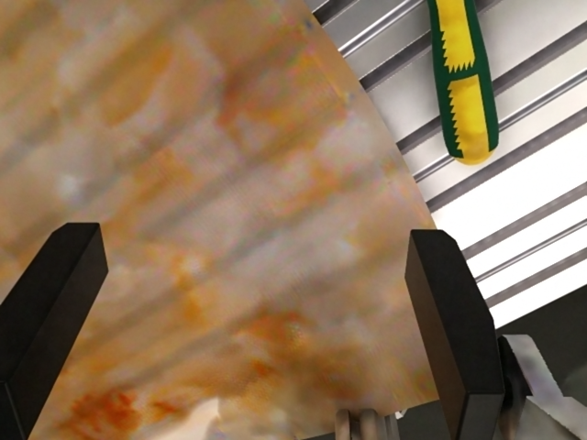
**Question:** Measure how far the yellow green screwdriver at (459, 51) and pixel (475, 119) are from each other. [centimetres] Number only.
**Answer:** 3.3

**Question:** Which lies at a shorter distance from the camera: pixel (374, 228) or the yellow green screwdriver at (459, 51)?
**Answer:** yellow green screwdriver at (459, 51)

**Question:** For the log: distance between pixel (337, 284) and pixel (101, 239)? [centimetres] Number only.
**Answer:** 19.2

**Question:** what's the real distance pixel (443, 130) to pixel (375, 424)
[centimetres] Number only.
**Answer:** 16.4

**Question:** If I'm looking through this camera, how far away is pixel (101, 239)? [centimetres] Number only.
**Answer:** 14.5

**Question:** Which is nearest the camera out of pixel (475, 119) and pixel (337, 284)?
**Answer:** pixel (475, 119)

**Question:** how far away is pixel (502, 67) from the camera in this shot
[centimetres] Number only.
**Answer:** 27.8

